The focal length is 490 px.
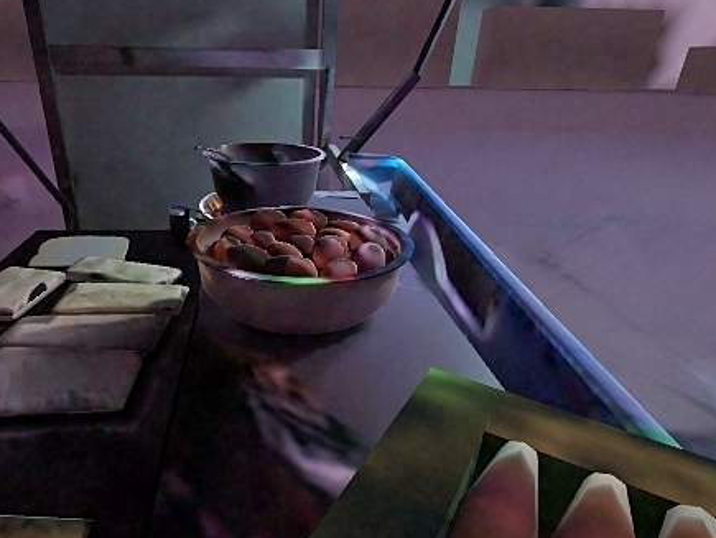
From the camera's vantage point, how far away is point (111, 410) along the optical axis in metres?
0.428

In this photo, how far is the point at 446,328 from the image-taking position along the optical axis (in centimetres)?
56.1

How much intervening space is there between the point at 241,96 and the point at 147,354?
1.254 meters

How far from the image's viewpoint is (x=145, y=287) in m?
0.645

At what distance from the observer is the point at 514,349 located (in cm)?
55.5

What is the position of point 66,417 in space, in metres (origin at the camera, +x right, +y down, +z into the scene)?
(-0.282, 0.146, 0.418)

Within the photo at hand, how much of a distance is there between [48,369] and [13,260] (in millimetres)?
827

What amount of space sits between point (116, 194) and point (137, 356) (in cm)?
131.3

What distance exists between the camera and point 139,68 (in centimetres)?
150.1

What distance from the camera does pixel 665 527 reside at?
0.838 ft

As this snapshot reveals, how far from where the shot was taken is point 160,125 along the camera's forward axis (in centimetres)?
157.3

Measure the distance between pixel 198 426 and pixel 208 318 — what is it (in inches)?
7.20

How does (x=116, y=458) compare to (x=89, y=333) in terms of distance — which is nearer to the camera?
(x=116, y=458)

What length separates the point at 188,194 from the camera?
1.671m

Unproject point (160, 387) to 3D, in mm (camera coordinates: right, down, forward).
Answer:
(-212, 129, 477)

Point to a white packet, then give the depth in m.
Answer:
[18, 288], 0.608 m
